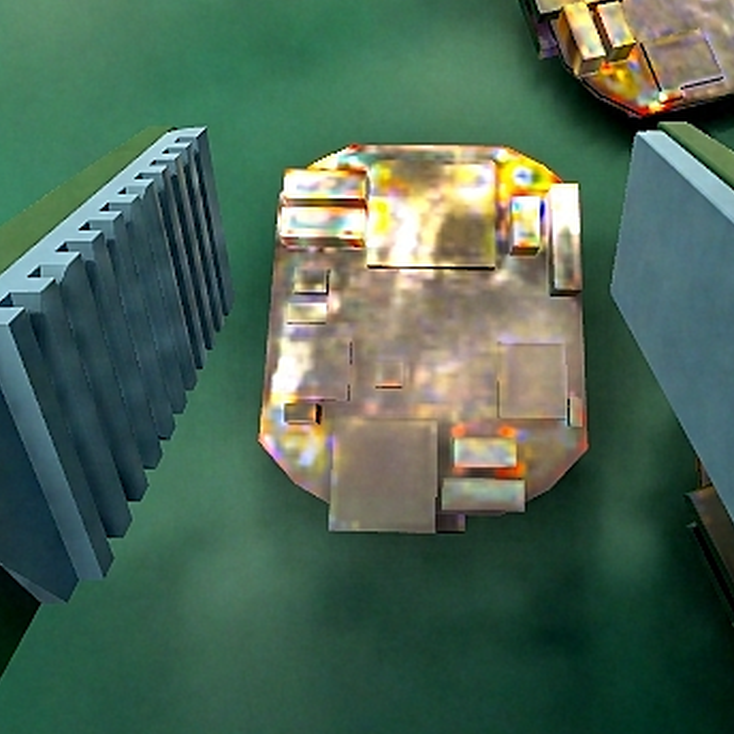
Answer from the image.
Is the spot at (329, 144) right of the gripper or left of it?

left

How far in the gripper's pointing direction does the spot at (329, 144) lie beyond the fingertips?

4.4 centimetres

